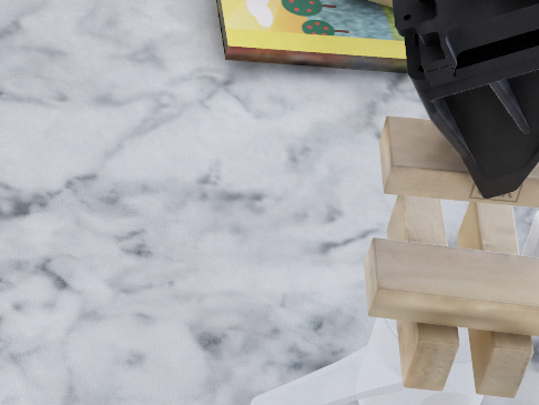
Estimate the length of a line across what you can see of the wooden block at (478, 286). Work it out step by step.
Physical size ≈ 2.7 cm
Edges: (474, 328), (483, 250)
Size in the image = √((483 − 474)² + (328 − 250)²) = 79 px
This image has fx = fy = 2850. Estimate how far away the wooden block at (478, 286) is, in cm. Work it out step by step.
Distance = focal length × physical size / size in the image = 2850 × 2.7 / 79 = 97.4 cm
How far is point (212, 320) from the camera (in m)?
1.044
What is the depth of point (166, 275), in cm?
105.6
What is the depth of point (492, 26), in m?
0.881
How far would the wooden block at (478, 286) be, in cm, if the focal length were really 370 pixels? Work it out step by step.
Distance = focal length × physical size / size in the image = 370 × 2.7 / 79 = 12.6 cm
